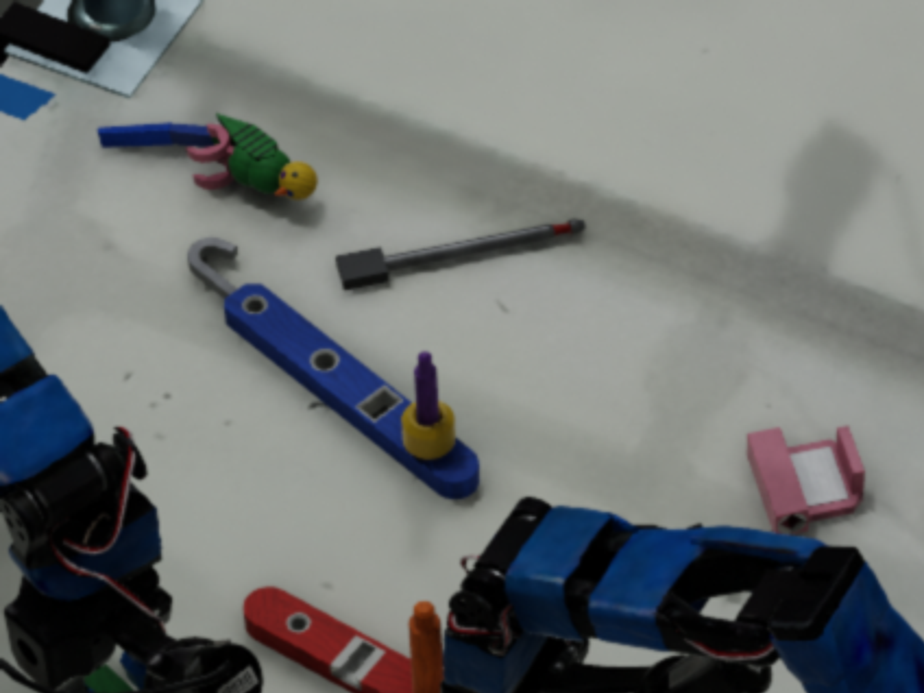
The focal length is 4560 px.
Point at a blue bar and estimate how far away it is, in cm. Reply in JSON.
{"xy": [282, 343], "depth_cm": 229.4}
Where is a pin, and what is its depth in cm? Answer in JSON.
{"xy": [369, 273], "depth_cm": 233.2}
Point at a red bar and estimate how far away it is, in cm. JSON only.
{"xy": [312, 643], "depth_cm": 217.4}
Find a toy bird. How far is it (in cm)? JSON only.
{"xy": [251, 153], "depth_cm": 235.5}
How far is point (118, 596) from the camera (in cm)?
206.7
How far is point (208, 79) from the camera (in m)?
2.430
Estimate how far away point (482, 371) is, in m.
2.302
